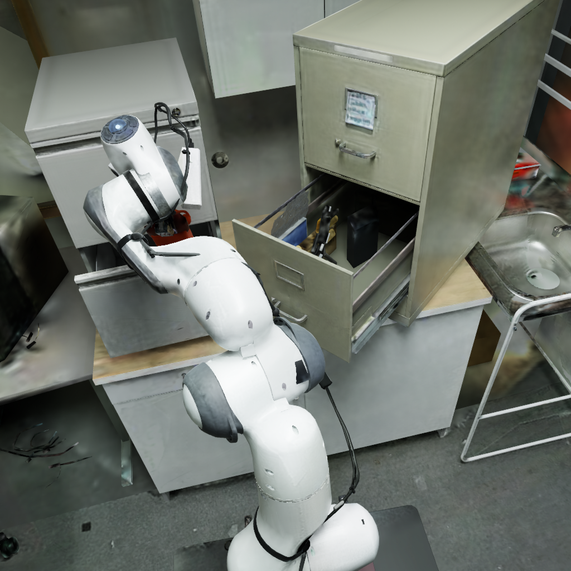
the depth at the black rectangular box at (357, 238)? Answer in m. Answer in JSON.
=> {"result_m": 1.5}
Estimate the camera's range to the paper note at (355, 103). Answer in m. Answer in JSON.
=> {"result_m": 1.2}
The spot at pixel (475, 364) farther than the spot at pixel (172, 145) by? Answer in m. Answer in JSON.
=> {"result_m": 1.3}
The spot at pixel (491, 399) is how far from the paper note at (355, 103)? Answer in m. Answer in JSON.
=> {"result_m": 1.7}
